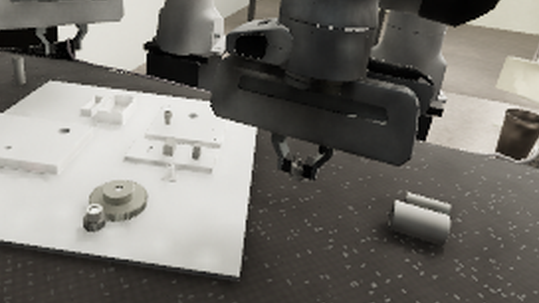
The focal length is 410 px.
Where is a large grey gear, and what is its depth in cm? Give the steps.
Location: (109, 199)
Edge pixels: (118, 180), (118, 221)
Apparent span = 221 - 180 = 41 px
True span ~ 4.7 cm
Distance from the camera = focal length * true span / apparent span = 410 * 4.7 / 41 = 47.0 cm
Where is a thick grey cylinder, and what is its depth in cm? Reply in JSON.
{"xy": [434, 224], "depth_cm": 44.7}
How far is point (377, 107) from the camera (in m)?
0.37
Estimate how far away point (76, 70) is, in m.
0.83
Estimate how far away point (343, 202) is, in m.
0.52
